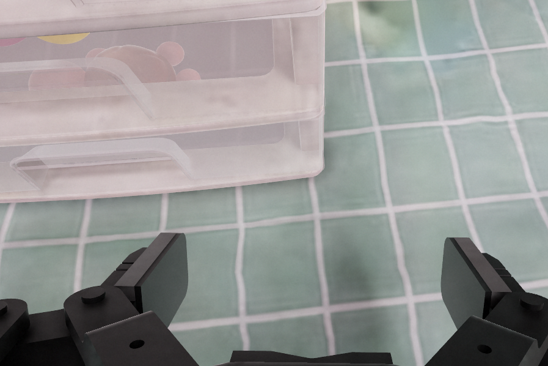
[request] Before grasping the surface at (221,298), what lateral and vertical alignment move is needed? Roughly is fine.
[reply] 5 cm to the left; 5 cm down.
[request] Teleop check — nudging the hand 4 cm forward, would it still be short of the surface at (221,298)? Yes or no?
[reply] Yes.
